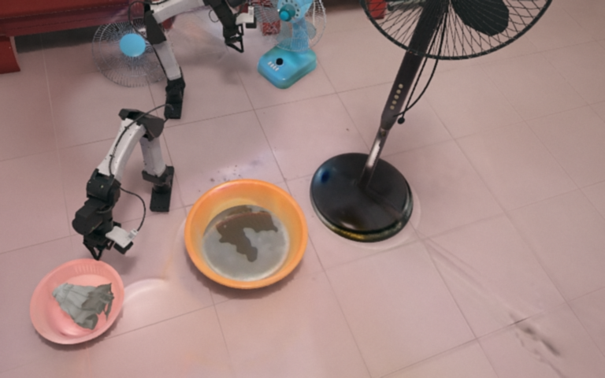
**Distance of the small blue electric fan located at (276, 66) relative to the wire fan guard located at (131, 44)? In cm, please. Roughly is fine. Leave out the unit.**
64

**Distance of the grey cloth located at (80, 302) relative to the orange basin located at (254, 221)? In cm, please. Roughly is fine. Leave out the unit.**
63

**Distance of the point at (373, 160) relative to the point at (497, 29)? In cm, please. Roughly is fine. Leave out the unit.**
71

**Distance of the point at (86, 14) relative to the point at (366, 157)? In cm, please. Roughly is fine. Leave out the unit.**
131

**Distance of the point at (0, 4) relative to the point at (502, 13)? In cm, please. Roughly is fine. Leave out the unit.**
185

